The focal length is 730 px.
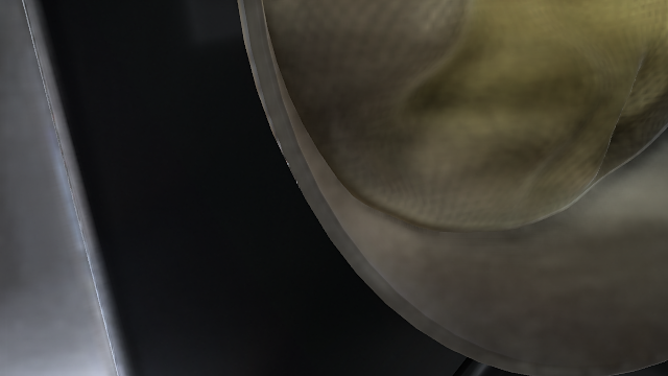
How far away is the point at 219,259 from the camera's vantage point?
188 mm

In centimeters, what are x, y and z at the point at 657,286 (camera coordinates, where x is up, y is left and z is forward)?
(-2.1, -6.8, 15.4)

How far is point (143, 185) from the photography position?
0.576 feet

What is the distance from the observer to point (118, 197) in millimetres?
173

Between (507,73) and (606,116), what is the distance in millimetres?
23

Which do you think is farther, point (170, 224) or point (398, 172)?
point (170, 224)

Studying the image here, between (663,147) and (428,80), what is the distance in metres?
0.072

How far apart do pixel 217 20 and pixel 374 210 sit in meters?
0.067

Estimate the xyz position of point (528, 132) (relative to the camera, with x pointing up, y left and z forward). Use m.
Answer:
(0.011, -0.037, 0.138)

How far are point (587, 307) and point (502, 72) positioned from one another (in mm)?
51

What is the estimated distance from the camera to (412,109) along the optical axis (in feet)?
0.466

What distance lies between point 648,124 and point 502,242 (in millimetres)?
43

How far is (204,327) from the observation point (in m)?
0.190

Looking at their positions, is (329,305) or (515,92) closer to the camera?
(515,92)

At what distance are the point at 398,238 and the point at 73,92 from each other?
0.081m

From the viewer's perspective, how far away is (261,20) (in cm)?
9.3

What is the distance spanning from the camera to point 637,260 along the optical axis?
0.161m

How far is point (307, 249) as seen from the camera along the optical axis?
0.199 metres

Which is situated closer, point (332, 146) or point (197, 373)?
point (332, 146)

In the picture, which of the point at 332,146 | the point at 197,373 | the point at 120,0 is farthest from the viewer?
the point at 197,373

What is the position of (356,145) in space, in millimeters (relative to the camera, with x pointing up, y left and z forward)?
(8, -4, 135)

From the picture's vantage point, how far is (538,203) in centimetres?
15.5

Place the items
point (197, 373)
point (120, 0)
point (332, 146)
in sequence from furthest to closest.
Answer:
point (197, 373) > point (120, 0) > point (332, 146)
